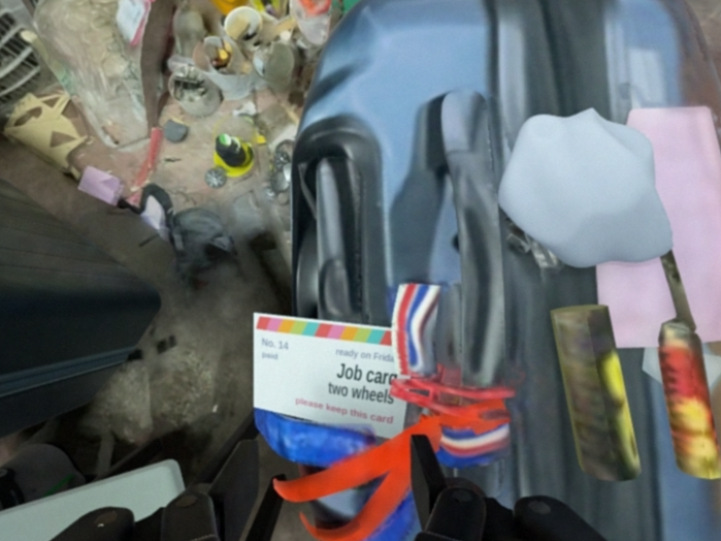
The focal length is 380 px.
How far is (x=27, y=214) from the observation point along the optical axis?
681 mm

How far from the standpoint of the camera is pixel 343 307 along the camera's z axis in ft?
0.69

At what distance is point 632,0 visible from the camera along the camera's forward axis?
0.23m

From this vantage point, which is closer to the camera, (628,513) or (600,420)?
(600,420)

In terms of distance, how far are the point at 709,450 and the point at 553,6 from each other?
0.25 metres

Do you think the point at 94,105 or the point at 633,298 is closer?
the point at 633,298

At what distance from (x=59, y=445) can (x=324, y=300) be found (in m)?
0.92

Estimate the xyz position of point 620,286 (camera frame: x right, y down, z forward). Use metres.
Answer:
(0.137, 0.008, 0.202)

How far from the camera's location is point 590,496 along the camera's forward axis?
0.679ft

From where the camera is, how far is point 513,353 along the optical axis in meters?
0.20

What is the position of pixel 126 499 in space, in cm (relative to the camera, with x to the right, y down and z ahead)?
(-25.0, 24.4, 40.0)

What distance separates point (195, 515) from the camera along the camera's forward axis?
96 mm

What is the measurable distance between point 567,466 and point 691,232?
143 mm

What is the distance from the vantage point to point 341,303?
0.693ft

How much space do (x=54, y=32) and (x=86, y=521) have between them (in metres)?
0.94

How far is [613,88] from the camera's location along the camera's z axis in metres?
0.22

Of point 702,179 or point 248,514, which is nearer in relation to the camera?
point 248,514

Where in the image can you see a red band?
[437,407]

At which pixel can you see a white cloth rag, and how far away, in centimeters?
[596, 201], 17.7 centimeters

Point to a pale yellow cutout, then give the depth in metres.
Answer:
(40, 123), 0.828 metres
